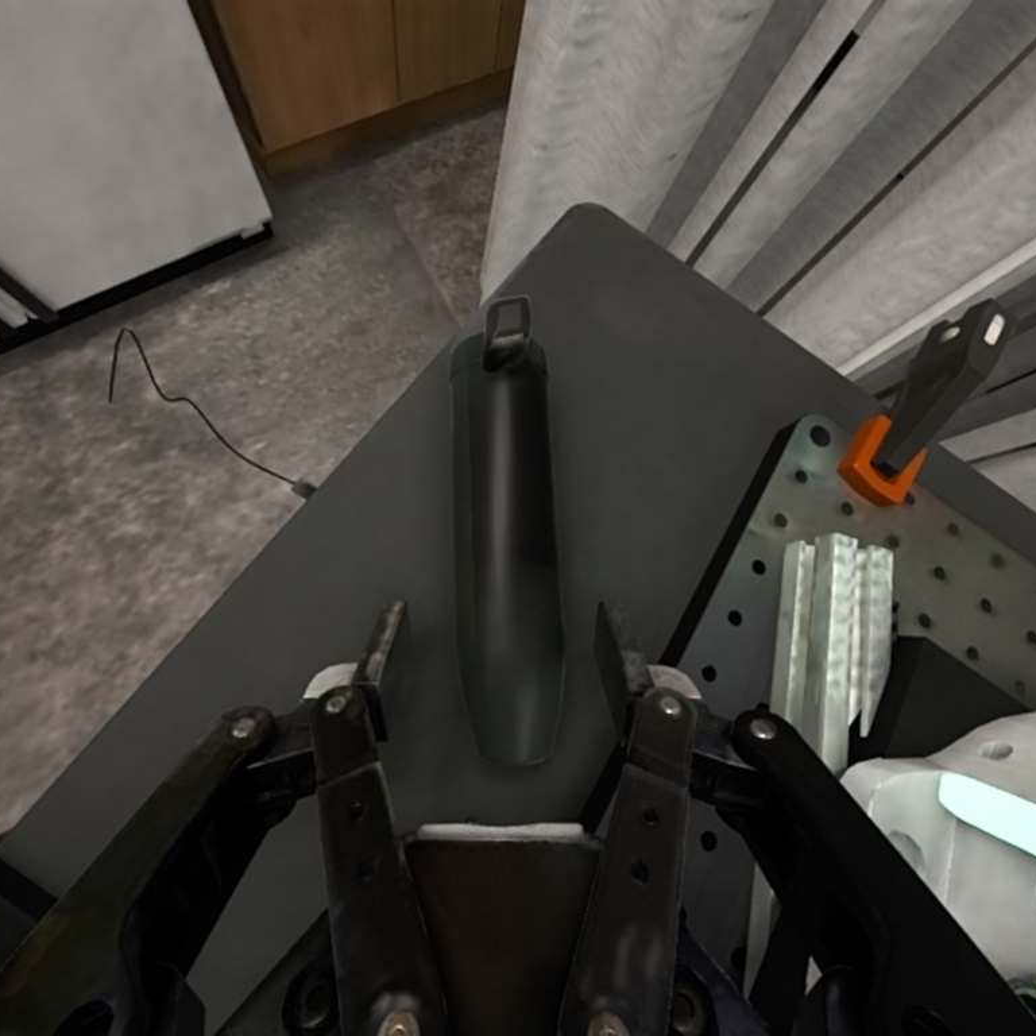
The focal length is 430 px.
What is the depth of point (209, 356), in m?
0.99
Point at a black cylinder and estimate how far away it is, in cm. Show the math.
Position in the image: (518, 650)
Edges: (501, 299), (513, 766)
Size in pixels = √((513 − 501)² + (766 − 299)²) = 467 px
Real size ≈ 14.8 cm
Distance from the camera = focal length × real size / size in pixels = 430 × 14.8 / 467 = 13.6 cm
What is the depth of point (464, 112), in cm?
126.4
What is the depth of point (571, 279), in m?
0.22
